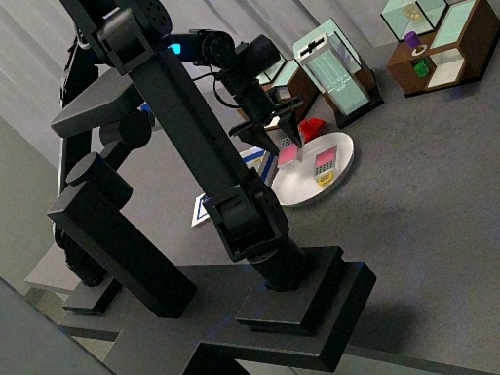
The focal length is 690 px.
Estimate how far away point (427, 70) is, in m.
1.223
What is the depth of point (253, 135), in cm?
131.3
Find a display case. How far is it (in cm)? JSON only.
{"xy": [461, 34], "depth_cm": 118.7}
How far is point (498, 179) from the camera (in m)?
0.987
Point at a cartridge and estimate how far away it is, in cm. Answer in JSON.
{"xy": [288, 150], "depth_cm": 132.0}
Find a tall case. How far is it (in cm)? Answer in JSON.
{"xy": [333, 75], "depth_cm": 133.6}
